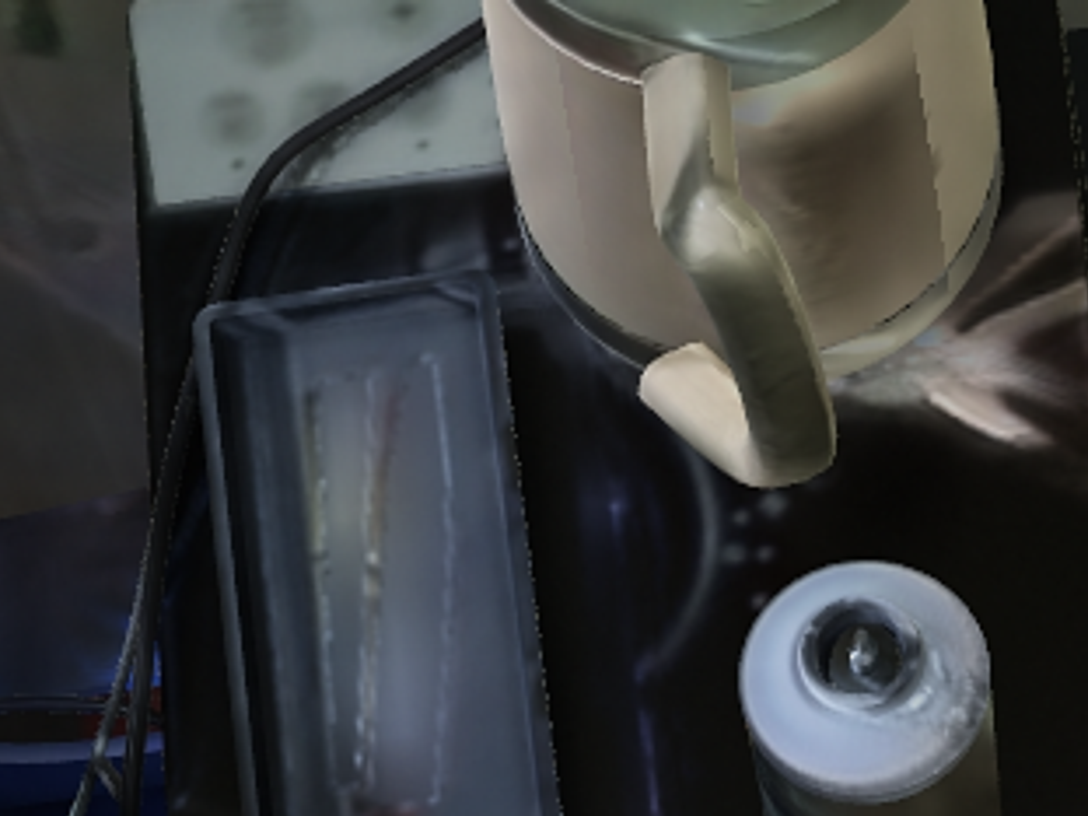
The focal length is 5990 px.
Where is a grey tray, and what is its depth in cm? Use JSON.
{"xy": [376, 586], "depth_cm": 186.6}
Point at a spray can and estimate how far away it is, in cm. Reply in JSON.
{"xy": [855, 747], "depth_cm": 166.4}
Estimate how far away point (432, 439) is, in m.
1.884
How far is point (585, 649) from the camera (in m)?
1.879
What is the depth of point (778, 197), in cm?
178.8
